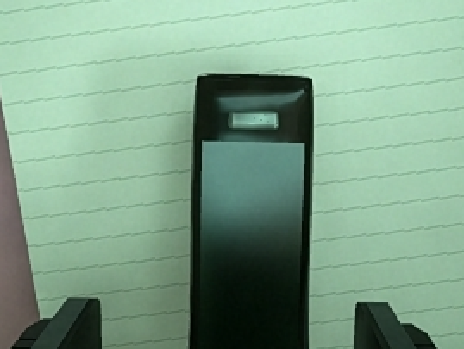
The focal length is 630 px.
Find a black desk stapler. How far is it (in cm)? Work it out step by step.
Location: (257, 273)
Opposite edges: (189, 276), (310, 277)
Apparent size = sqrt((310 - 189)^2 + (277 - 276)^2) = 121 px
Physical size: about 2.5 cm
Depth = focal length * physical size / apparent size = 630 * 2.5 / 121 = 13.0 cm
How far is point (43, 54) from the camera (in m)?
0.17
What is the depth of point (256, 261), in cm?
13.2
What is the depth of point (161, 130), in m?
0.17
